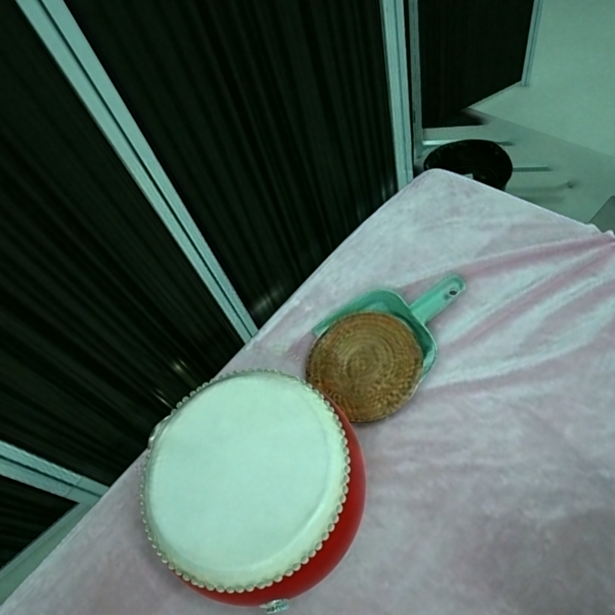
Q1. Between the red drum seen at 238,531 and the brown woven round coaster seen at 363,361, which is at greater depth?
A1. The brown woven round coaster.

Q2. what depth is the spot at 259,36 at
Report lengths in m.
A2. 0.819 meters.

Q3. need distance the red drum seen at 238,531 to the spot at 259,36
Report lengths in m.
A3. 0.752 meters.

